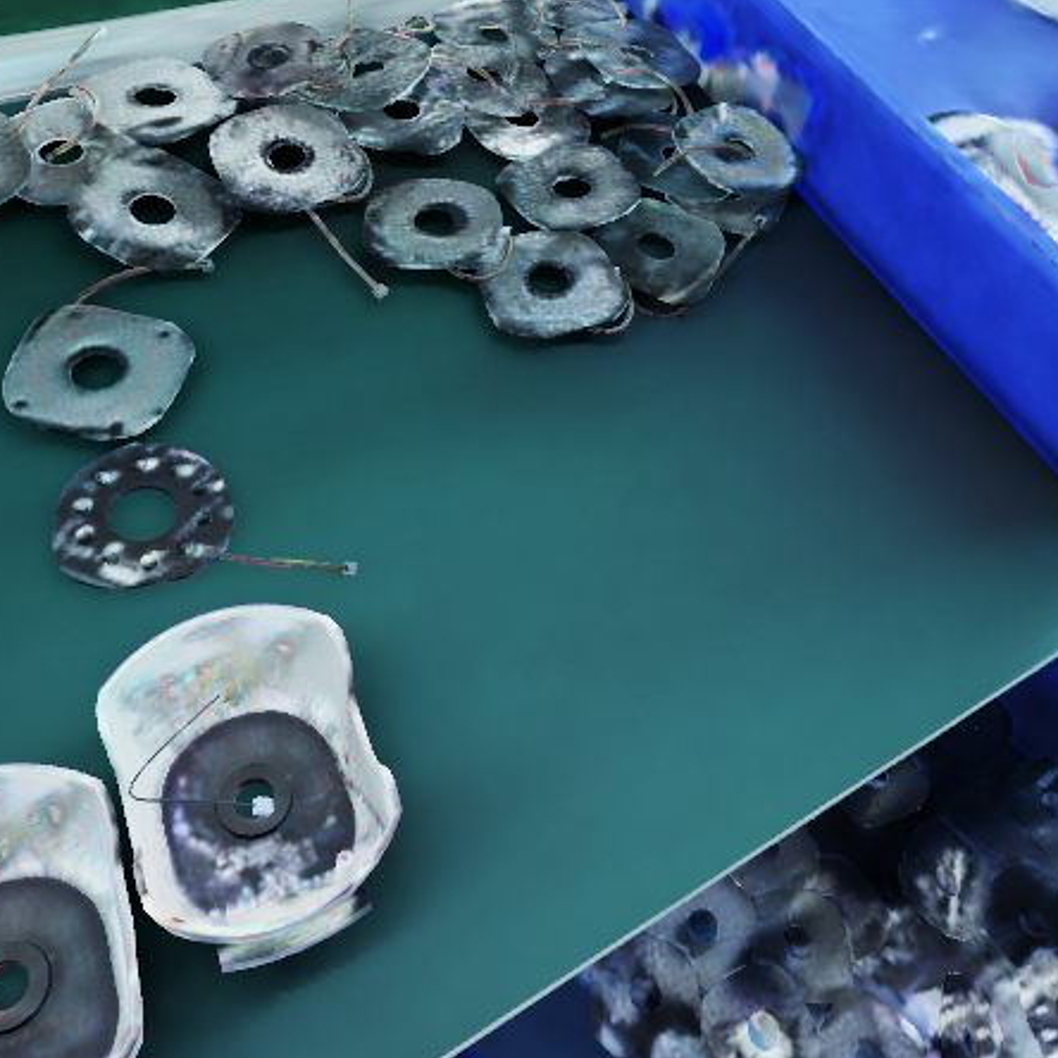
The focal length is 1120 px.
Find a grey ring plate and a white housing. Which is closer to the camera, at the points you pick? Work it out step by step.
Grey ring plate: pixel (101, 418), depth ≈ 38.7 cm
White housing: pixel (222, 668), depth ≈ 33.2 cm
Compare the depths: 33.2 < 38.7
Answer: white housing
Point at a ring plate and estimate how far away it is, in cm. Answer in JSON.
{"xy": [613, 187], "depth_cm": 50.3}
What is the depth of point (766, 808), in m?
0.352
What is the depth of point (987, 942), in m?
0.667
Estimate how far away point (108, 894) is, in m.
0.295
